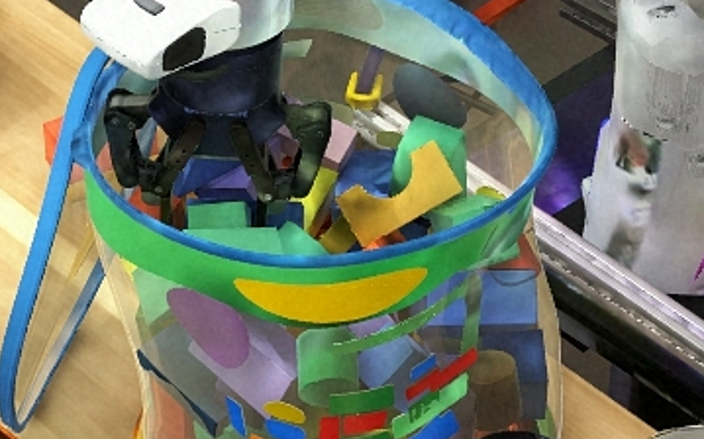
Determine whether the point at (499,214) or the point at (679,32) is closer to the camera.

point at (499,214)

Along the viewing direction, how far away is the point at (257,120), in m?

1.73

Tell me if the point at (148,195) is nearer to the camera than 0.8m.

Nope

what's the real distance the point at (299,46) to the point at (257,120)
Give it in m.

0.19

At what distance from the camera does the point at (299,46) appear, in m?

1.91

